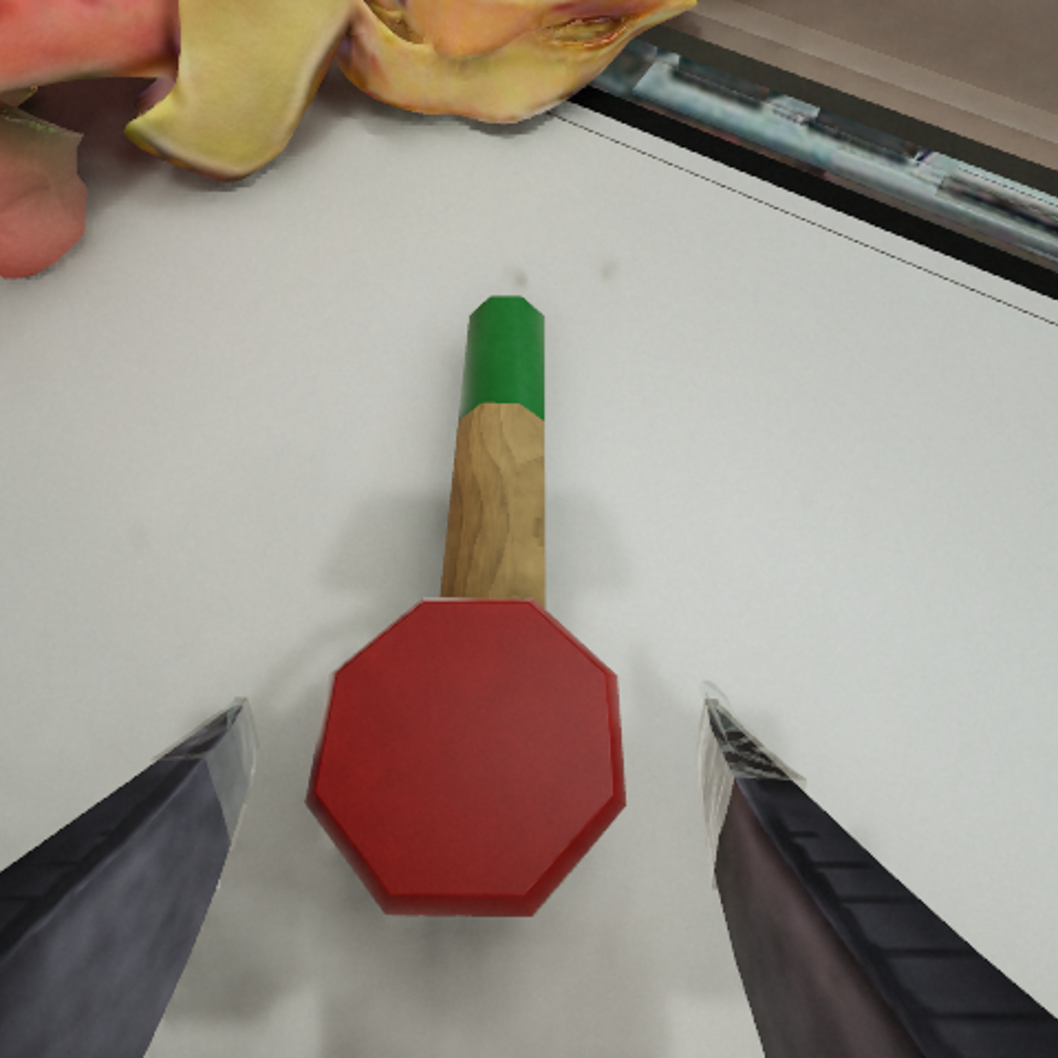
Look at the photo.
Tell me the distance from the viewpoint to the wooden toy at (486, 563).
0.124 metres from the camera.
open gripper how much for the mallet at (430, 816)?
0.041 metres wide.
